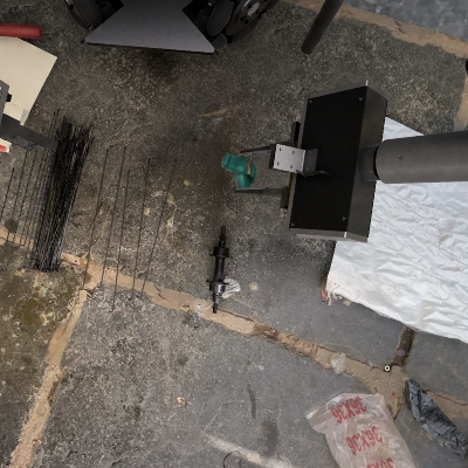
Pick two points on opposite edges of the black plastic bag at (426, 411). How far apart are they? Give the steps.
Physical span ≈ 16.1 cm
Opposite edges: (404, 386), (466, 457)
Span in pixels = √((466 - 404)² + (457 - 386)²) = 94 px
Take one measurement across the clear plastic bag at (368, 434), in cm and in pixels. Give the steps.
Physical span ≈ 12.1 cm
Opposite edges: (331, 453), (394, 422)
Span in pixels = √((394 - 331)² + (453 - 422)²) = 70 px
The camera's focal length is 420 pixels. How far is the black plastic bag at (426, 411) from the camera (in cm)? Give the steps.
Depth = focal length × physical span / span in pixels = 420 × 16.1 / 94 = 71.9 cm
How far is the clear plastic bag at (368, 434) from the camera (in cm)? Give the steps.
Depth = focal length × physical span / span in pixels = 420 × 12.1 / 70 = 72.6 cm
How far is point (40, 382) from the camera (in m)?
0.751
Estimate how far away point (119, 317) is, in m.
0.754
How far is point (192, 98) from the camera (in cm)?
76.6
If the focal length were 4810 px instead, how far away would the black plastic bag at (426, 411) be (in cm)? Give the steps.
Depth = focal length × physical span / span in pixels = 4810 × 16.1 / 94 = 823.8 cm
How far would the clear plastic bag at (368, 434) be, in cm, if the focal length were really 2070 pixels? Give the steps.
Depth = focal length × physical span / span in pixels = 2070 × 12.1 / 70 = 357.8 cm
